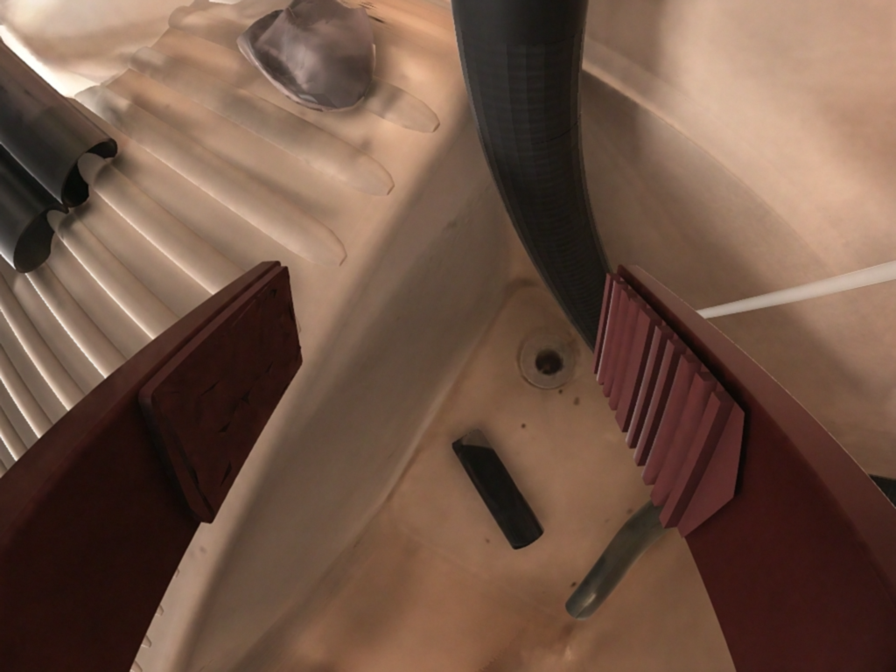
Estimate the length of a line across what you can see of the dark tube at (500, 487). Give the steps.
True size ~ 3.3 cm
Edges: (482, 499), (513, 479)
Size in pixels = sqrt((513 - 482)**2 + (499 - 479)**2) = 37 px
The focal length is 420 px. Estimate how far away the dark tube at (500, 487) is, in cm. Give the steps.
Depth = focal length * true size / size in pixels = 420 * 3.3 / 37 = 37.5 cm
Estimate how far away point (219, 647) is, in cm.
14.9
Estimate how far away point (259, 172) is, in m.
0.124
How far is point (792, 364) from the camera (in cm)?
20.8
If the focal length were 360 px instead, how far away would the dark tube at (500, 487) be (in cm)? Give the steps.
Depth = focal length * true size / size in pixels = 360 * 3.3 / 37 = 32.1 cm
